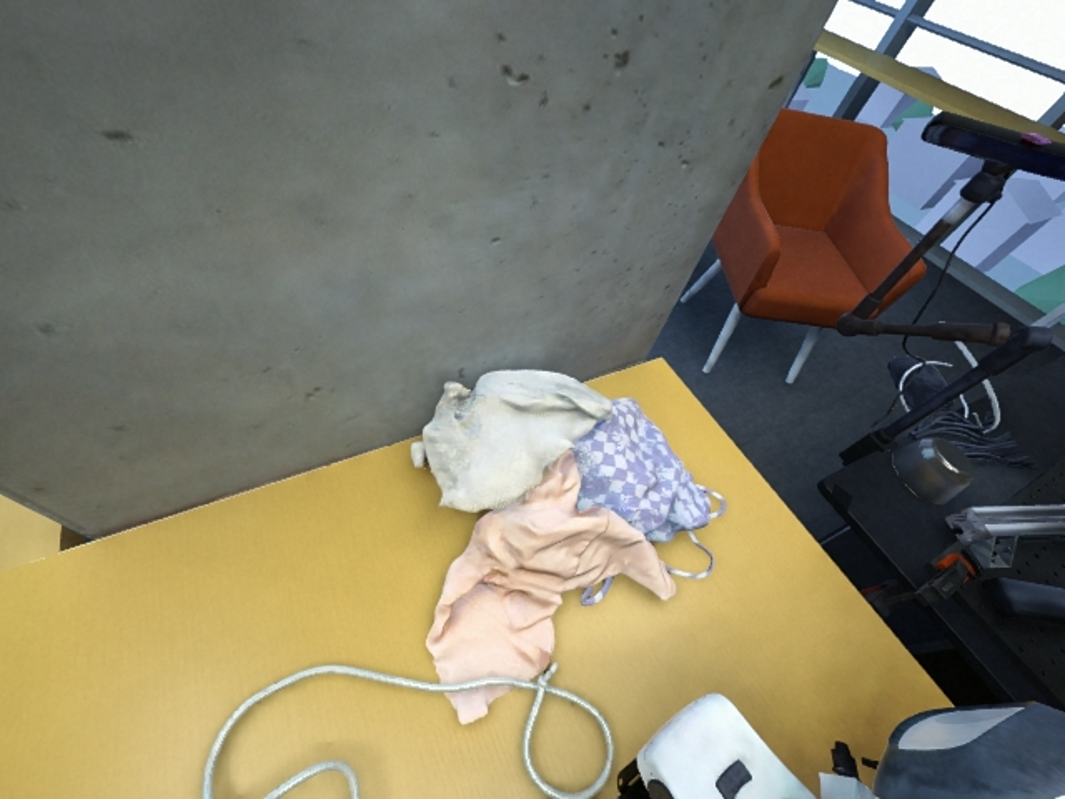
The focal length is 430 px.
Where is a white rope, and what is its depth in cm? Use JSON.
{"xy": [320, 669], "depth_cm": 39.2}
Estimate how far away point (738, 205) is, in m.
1.513
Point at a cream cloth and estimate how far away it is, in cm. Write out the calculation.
Pixel: (526, 406)
Opposite edges: (439, 484), (558, 372)
Size in the image = √((558 − 439)² + (484 − 372)²) = 163 px
Physical size ≈ 19.1 cm
Depth = focal length × physical size ÷ size in the image = 430 × 19.1 ÷ 163 = 50.4 cm
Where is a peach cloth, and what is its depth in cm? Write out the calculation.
Pixel: (543, 525)
Opposite edges: (436, 668), (624, 519)
Size in the image = √((624 − 436)² + (668 − 519)²) = 240 px
Physical size ≈ 23.4 cm
Depth = focal length × physical size ÷ size in the image = 430 × 23.4 ÷ 240 = 41.9 cm
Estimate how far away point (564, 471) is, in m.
0.464
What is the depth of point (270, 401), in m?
0.404
